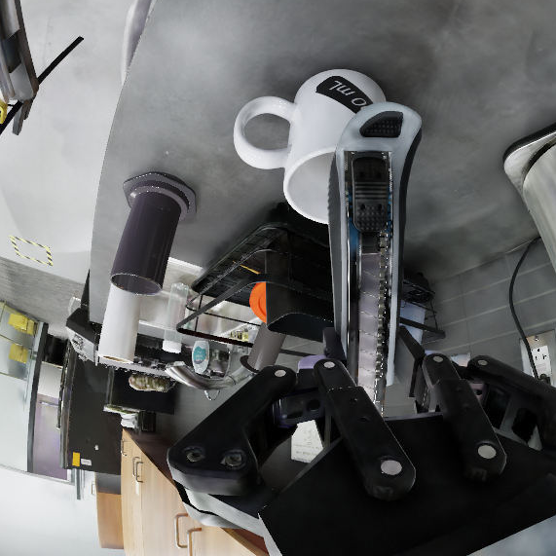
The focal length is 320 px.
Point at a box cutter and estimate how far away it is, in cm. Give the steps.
Location: (373, 215)
Endpoints: (330, 252), (403, 261)
Size in pixels = √((403 − 330)² + (261 − 252)²) = 74 px
Physical size ≈ 3.4 cm
Depth = focal length × physical size / size in pixels = 320 × 3.4 / 74 = 14.7 cm
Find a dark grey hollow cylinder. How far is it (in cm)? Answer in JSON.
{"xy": [169, 206], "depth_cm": 34.2}
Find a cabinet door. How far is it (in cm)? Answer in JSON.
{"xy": [136, 514], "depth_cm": 115.9}
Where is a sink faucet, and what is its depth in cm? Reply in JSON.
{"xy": [202, 383], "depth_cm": 69.9}
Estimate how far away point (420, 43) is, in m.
0.201
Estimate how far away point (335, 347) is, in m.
0.138
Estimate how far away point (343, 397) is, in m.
0.089
